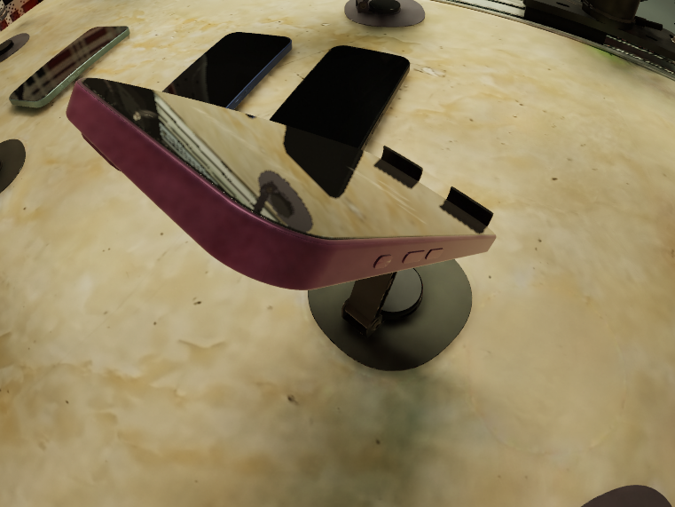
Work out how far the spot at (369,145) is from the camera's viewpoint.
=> ~302 millimeters.
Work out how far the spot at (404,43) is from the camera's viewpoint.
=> ~383 millimeters.
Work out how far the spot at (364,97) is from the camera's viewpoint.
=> ~316 millimeters.
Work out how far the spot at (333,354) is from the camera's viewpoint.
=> ~218 millimeters.
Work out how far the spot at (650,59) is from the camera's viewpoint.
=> ~397 millimeters.
